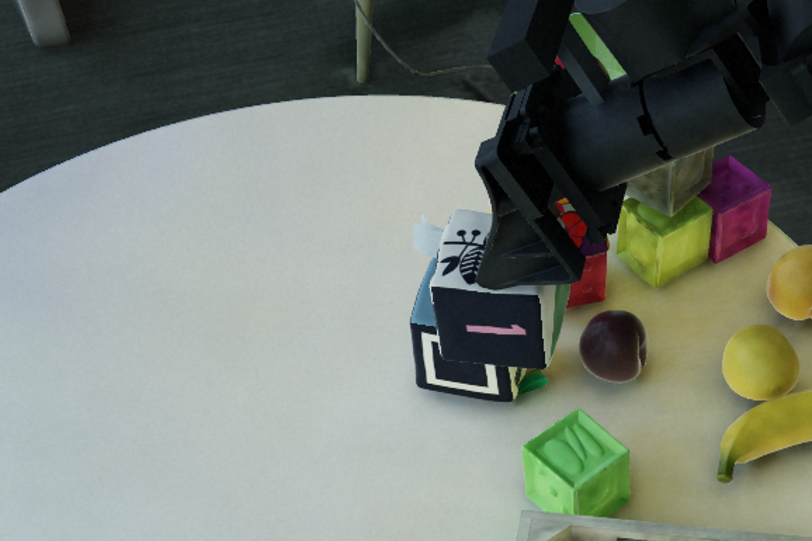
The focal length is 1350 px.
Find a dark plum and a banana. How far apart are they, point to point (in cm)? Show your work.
Dark plum: pixel (611, 347), depth ≈ 101.4 cm
Banana: pixel (763, 432), depth ≈ 96.7 cm
Offset in the image plane ≈ 12.2 cm
Depth offset = 101.4 − 96.7 = 4.7 cm
Total distance = √(offset in the image plane² + depth offset²) = √(12.2² + 4.7²) = 13.1 cm
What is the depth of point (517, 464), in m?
1.005
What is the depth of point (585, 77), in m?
0.757
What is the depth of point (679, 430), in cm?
101.4
